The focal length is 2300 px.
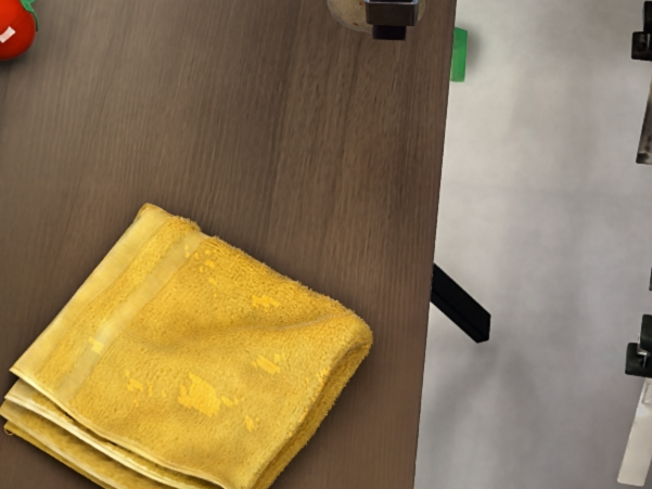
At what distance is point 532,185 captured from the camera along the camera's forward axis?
235.2 cm

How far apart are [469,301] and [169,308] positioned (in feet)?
2.679

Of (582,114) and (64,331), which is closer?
(64,331)

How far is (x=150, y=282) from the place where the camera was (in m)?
1.430

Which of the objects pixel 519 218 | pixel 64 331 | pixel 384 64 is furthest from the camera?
pixel 519 218

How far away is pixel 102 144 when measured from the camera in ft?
4.951

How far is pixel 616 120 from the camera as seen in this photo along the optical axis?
239.7cm

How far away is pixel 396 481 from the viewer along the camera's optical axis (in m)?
1.375

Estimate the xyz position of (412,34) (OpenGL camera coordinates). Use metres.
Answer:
(0.059, 0.143, -1.559)

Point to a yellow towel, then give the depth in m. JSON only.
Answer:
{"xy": [179, 401], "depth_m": 1.385}

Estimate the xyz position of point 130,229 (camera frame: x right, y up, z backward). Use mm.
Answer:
(-123, 10, -1441)

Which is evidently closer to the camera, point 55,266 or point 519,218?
point 55,266

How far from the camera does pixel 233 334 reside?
1.404 meters

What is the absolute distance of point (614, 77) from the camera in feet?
7.966

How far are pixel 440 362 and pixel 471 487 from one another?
138mm

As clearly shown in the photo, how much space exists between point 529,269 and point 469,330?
125 mm

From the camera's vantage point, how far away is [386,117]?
152.1 cm

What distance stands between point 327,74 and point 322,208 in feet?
0.356
